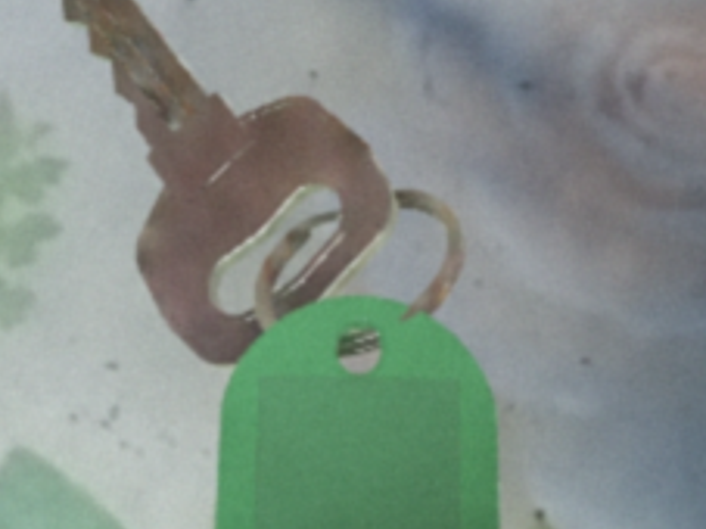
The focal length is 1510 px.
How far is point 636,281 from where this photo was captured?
0.236 meters

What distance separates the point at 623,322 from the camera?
0.235 meters

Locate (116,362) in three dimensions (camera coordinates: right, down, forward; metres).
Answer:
(-0.034, 0.014, 0.218)

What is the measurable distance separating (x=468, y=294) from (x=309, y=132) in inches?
3.76

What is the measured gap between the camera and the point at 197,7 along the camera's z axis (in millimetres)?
232

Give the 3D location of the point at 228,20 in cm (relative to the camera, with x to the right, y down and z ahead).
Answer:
(-1.9, -3.8, 23.3)

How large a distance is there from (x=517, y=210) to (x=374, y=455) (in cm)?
12.1

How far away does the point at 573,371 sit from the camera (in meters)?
0.231

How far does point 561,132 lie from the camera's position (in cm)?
23.9

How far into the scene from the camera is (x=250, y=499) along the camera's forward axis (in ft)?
0.385

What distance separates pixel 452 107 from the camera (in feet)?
0.777

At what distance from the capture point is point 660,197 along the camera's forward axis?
240 mm

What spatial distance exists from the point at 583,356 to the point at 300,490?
12.1cm

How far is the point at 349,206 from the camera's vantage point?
13.6cm

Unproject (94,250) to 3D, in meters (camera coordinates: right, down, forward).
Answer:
(-0.038, -0.002, 0.221)
